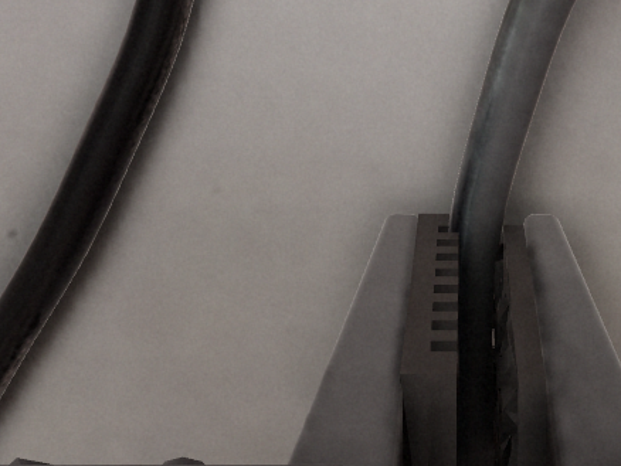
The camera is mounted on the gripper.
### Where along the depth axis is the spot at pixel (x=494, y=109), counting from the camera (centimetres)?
around 11.9 centimetres

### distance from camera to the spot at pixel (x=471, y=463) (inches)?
around 5.2 inches

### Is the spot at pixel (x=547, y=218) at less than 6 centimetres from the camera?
no

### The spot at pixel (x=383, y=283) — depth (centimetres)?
around 11.1 centimetres

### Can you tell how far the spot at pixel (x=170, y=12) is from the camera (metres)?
around 0.134 metres

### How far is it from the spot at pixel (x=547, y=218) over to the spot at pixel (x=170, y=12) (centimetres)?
around 4.4 centimetres

